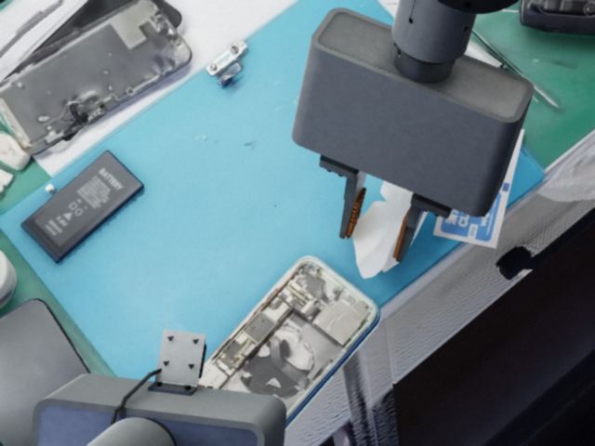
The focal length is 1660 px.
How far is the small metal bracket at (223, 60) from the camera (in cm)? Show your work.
Actual span ≈ 3.6 cm
Edge pixels: (208, 73), (245, 44)
Apparent span = √((245 − 208)² + (73 − 44)²) = 47 px
Distance from the camera = focal length × actual span / apparent span = 1660 × 3.6 / 47 = 127.1 cm
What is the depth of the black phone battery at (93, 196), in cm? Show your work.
Actual span ≈ 8.4 cm
Edge pixels: (38, 244), (126, 168)
Apparent span = √((126 − 38)² + (244 − 168)²) = 116 px
Distance from the camera = focal length × actual span / apparent span = 1660 × 8.4 / 116 = 120.2 cm
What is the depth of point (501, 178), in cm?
104.6
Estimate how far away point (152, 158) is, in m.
1.21
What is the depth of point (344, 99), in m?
1.03
